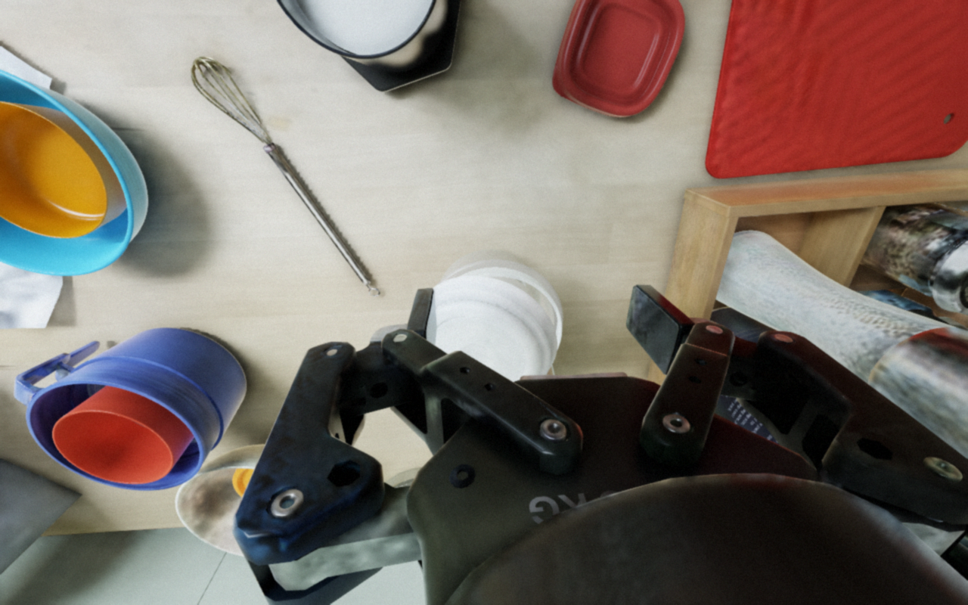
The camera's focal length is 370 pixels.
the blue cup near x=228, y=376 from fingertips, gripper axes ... left 22.2 cm, down 11.2 cm and forward 9.5 cm
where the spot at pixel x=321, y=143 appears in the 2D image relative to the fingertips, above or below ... above
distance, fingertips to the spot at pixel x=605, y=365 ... 20.4 cm
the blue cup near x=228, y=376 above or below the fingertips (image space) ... below
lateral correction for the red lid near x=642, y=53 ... right 8.1 cm
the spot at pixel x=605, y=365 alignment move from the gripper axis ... right 9.9 cm and down 13.1 cm
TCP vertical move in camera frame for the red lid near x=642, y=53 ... up
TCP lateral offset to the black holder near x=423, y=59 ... left 4.9 cm
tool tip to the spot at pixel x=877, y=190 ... 24.5 cm
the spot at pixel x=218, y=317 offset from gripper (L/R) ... left 23.0 cm
